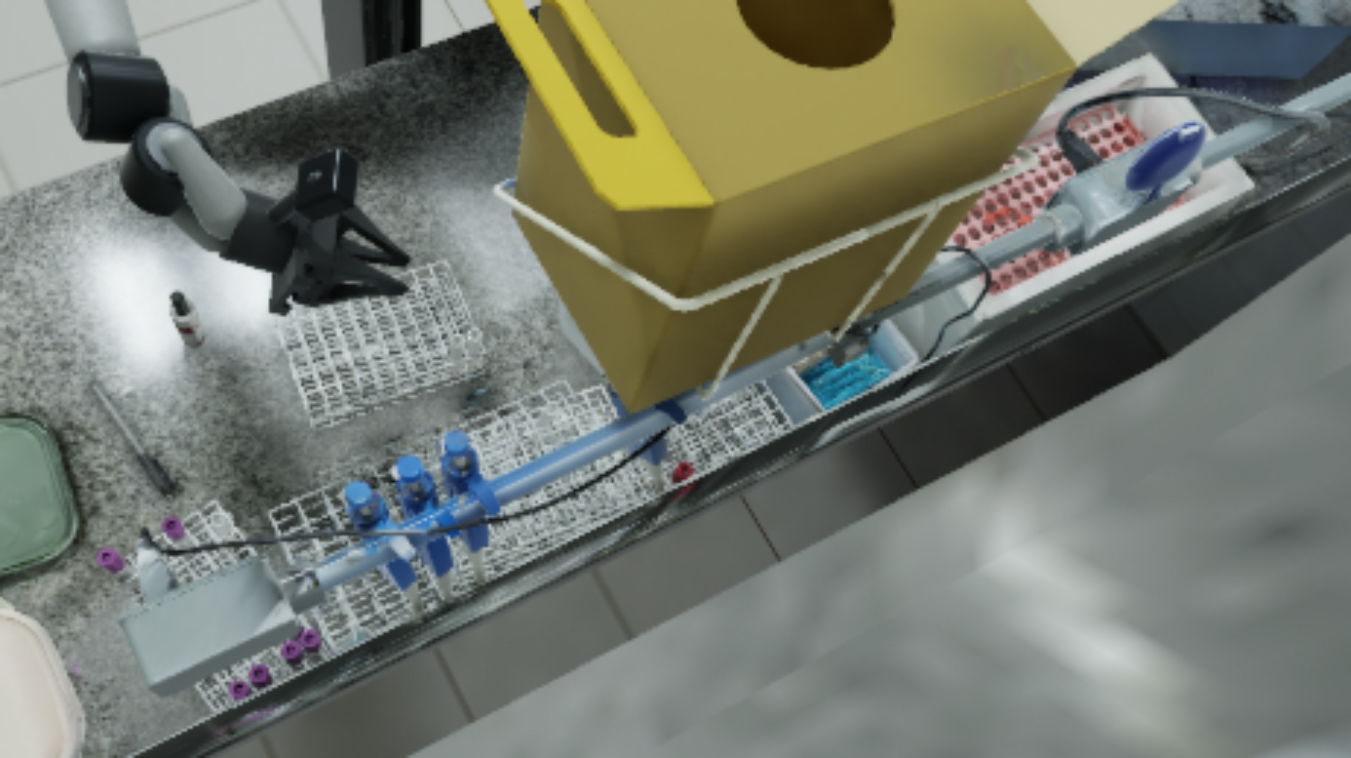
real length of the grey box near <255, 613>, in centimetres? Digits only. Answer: 12.0
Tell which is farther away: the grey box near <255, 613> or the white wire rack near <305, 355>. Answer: white wire rack
